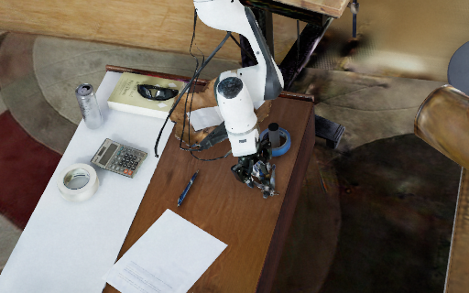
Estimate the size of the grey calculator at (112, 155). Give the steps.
True size ≈ 14.3 cm
Edges: (97, 150), (140, 166)
Size in the image = √((140 - 97)² + (166 - 150)²) = 46 px
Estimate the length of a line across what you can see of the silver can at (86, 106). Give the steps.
True size ≈ 5.7 cm
Edges: (80, 109), (98, 103)
Size in the image = √((98 - 80)² + (109 - 103)²) = 19 px
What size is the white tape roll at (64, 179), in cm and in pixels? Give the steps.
True size ≈ 11.6 cm
Edges: (59, 190), (97, 175)
Size in the image = √((97 - 59)² + (190 - 175)²) = 41 px
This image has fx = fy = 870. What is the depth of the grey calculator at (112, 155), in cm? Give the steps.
Distance from the camera = focal length × true size / size in the image = 870 × 14.3 / 46 = 270.5 cm
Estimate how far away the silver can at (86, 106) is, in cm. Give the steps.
Distance from the camera = focal length × true size / size in the image = 870 × 5.7 / 19 = 261.0 cm
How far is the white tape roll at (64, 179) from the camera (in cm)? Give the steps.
Distance from the camera = focal length × true size / size in the image = 870 × 11.6 / 41 = 246.1 cm
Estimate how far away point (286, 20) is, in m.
3.544
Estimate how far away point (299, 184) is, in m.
2.677
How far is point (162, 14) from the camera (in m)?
3.636
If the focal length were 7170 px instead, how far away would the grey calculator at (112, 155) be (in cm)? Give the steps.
Distance from the camera = focal length × true size / size in the image = 7170 × 14.3 / 46 = 2228.9 cm
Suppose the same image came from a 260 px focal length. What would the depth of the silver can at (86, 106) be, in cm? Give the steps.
Distance from the camera = focal length × true size / size in the image = 260 × 5.7 / 19 = 78.0 cm
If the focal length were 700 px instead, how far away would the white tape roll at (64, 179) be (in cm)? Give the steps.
Distance from the camera = focal length × true size / size in the image = 700 × 11.6 / 41 = 198.0 cm
